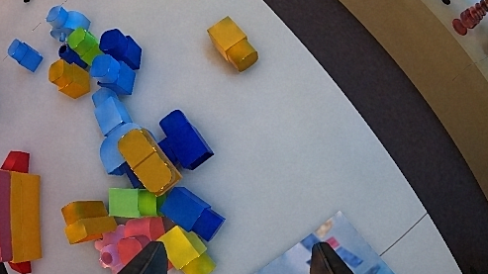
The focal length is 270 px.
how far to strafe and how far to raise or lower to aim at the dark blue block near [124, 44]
14.3 centimeters left, then 4.3 centimeters up
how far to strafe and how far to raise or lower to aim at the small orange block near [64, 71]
22.3 centimeters left, then 1.9 centimeters up
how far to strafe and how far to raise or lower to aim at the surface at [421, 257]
20.3 centimeters right, then 16.2 centimeters down
